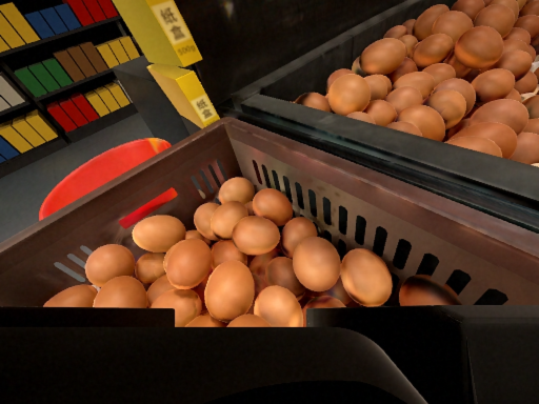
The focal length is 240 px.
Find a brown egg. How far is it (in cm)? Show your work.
Pixel: (311, 255)
Edge pixels: (316, 236), (316, 291)
Apparent span = 291 - 236 = 55 px
True span: about 4.6 cm
Distance = focal length * true span / apparent span = 240 * 4.6 / 55 = 20.1 cm
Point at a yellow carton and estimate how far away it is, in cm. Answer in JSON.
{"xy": [150, 32], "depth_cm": 25.6}
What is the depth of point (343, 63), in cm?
40.1
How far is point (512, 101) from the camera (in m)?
0.21
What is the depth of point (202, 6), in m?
0.28
